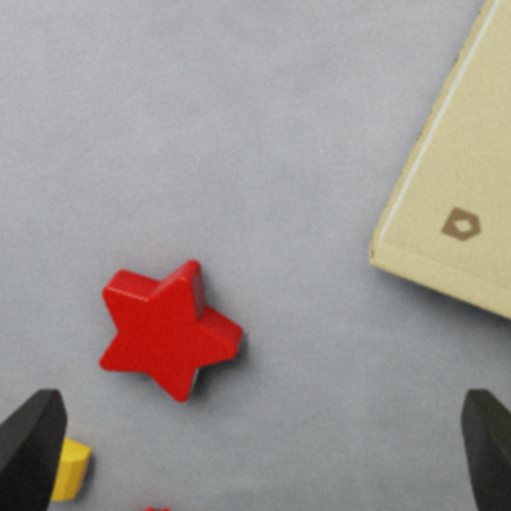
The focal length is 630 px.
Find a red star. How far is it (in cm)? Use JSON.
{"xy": [158, 343], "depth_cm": 26.9}
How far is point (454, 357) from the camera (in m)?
0.271
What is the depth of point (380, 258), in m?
0.223
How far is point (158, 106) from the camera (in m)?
0.243
